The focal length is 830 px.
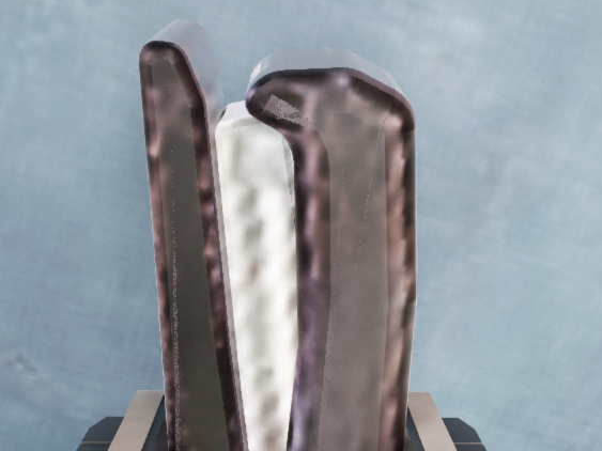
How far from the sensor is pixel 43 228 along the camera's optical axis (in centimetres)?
20.1

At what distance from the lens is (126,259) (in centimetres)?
20.4

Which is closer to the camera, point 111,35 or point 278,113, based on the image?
point 278,113

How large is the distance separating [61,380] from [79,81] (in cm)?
7.8

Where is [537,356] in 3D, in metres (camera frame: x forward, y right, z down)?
(0.217, 0.063, 0.035)

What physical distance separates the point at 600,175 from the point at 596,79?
2.4 centimetres

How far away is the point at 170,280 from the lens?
0.12m

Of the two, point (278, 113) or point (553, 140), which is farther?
point (553, 140)

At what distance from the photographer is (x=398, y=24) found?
18.6cm

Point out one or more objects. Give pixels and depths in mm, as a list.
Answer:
- stapler (249, 227): 126 mm

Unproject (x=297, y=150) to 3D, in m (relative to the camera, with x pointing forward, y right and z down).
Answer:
(0.117, 0.000, -0.011)

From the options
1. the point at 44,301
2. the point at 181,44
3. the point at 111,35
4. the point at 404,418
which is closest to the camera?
the point at 181,44

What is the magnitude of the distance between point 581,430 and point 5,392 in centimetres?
15.6

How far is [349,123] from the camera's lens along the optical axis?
11.4 centimetres

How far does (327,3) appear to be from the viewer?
18.4 cm

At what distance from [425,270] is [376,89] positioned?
0.329 ft

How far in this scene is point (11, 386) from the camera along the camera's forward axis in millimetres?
215

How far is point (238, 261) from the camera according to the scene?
0.420ft
